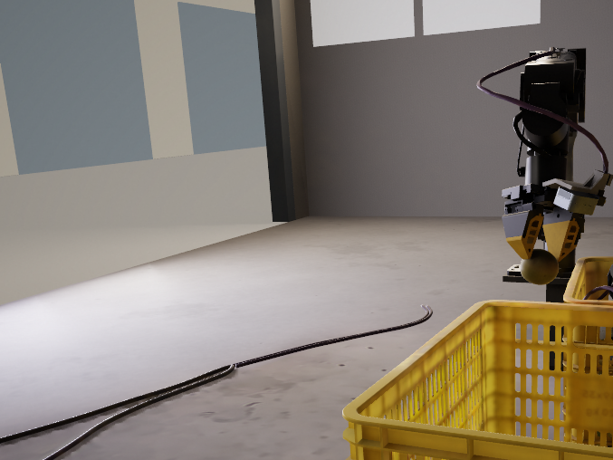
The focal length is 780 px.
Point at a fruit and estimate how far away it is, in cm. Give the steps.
Location: (541, 267)
Endpoints: (525, 279), (554, 255)
Span in pixels = sqrt((554 - 525)**2 + (279 - 255)**2) = 38 px
True span ~ 5.0 cm
Depth = focal length * true span / span in pixels = 780 * 5.0 / 38 = 102.6 cm
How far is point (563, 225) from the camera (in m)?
1.09
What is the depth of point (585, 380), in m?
1.11
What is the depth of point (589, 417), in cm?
111.6
